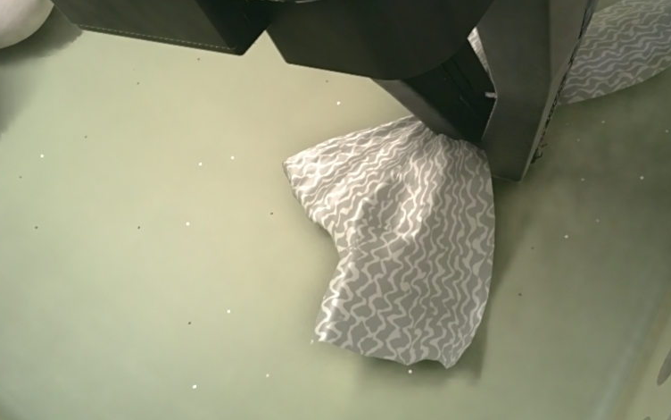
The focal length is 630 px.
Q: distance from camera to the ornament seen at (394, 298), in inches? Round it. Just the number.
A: 5
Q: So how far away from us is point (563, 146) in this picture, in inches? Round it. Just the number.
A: 6
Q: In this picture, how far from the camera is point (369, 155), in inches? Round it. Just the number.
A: 6
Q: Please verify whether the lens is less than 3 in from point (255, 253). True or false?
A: false
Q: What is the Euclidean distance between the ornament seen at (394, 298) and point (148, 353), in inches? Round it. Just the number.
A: 2
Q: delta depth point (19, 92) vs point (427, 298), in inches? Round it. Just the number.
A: 2
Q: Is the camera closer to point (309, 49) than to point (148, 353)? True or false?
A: true
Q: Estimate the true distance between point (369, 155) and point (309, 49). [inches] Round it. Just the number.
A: 3
